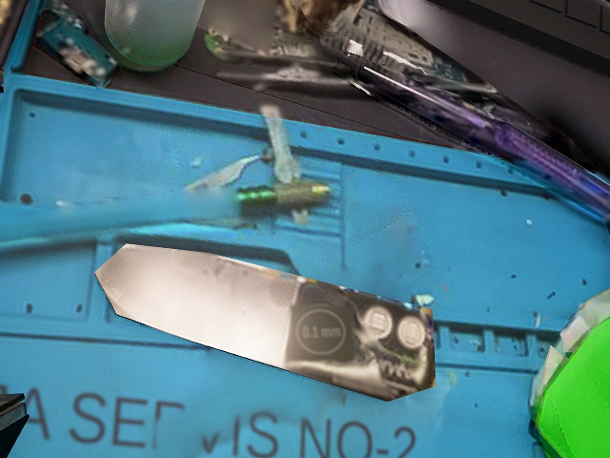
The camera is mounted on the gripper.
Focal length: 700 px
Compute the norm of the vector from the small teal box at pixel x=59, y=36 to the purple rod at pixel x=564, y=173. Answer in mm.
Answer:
204 millimeters
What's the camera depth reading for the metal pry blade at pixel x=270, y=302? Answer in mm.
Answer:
239 millimeters
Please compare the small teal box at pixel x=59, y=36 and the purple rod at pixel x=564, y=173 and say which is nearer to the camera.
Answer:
the small teal box
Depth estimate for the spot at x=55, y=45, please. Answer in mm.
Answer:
241 millimeters
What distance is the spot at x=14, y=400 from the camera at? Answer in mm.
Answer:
151 millimeters
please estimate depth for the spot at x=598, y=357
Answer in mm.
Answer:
268 millimeters
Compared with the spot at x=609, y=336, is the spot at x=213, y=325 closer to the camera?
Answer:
yes
